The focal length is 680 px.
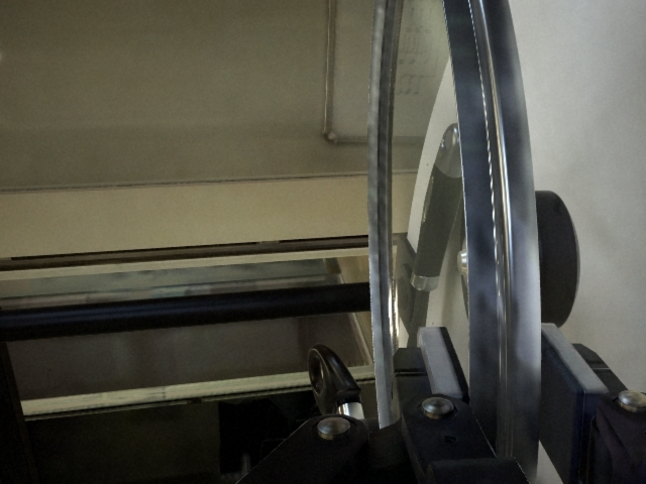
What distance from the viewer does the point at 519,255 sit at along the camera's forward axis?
0.120 meters

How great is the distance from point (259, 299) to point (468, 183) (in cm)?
48.8

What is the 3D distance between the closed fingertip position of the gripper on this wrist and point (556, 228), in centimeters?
7.6

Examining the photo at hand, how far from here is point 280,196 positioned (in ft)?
5.526

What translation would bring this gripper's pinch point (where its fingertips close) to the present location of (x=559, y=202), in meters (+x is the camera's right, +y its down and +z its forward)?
(0.041, -0.042, 0.064)

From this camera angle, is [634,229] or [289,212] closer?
[634,229]

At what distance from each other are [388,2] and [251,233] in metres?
1.449

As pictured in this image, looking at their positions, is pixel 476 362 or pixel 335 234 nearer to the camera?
pixel 476 362

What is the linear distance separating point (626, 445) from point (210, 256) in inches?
67.04

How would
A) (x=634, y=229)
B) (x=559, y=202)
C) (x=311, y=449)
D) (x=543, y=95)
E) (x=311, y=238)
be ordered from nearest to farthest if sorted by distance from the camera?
(x=311, y=449) < (x=559, y=202) < (x=634, y=229) < (x=543, y=95) < (x=311, y=238)

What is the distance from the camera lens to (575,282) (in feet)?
0.721

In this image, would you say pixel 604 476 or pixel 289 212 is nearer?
pixel 604 476

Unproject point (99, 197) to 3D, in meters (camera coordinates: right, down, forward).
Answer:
(-0.517, -0.104, 1.603)

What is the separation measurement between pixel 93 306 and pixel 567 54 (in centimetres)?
42.7

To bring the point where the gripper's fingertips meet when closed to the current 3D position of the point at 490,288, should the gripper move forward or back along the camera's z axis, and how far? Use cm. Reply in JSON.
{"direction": "back", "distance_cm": 3.9}

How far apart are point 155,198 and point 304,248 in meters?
0.409

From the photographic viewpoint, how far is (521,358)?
12.0 centimetres

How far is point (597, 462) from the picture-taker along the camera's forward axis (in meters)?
0.120

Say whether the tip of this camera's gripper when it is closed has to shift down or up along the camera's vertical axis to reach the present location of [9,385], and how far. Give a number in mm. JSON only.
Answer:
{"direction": "down", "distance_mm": 96}

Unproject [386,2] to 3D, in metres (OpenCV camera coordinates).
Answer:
(0.027, -0.101, 0.287)

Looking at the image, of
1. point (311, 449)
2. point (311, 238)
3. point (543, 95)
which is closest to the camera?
point (311, 449)

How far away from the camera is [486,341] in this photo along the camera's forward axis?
0.125m

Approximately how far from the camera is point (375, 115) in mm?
337

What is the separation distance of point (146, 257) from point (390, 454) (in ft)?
5.560

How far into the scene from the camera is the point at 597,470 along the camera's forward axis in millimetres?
120

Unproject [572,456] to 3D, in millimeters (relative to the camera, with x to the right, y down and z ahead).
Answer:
(48, 41, 129)

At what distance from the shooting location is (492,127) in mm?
126
